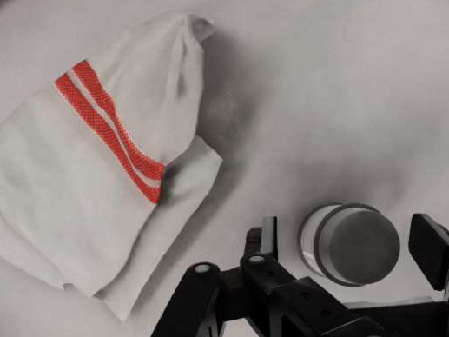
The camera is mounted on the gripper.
Operator: Given the gripper's current pointing direction, how far ahead of the fingertips is the red striped towel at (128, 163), in centimetres?
Robot: ~1.1 centimeters
Operator: How far off is pixel (45, 49) from the fingertips in each gripper direction, in centimetres?
Robot: left: 21.1 centimeters, up: 11.1 centimeters, forward: 8.6 centimeters
Operator: How far must you still advance to be level with pixel (386, 18), in centimetres?
Robot: ~8.6 centimeters
Operator: how much left or right till im lined up with the red striped towel
Use centimetres.
Robot: left: 11.0 centimeters
Operator: Is pixel (386, 18) left or right of the gripper, and by how much, in centimetres?
Robot: right: 4.7 centimeters
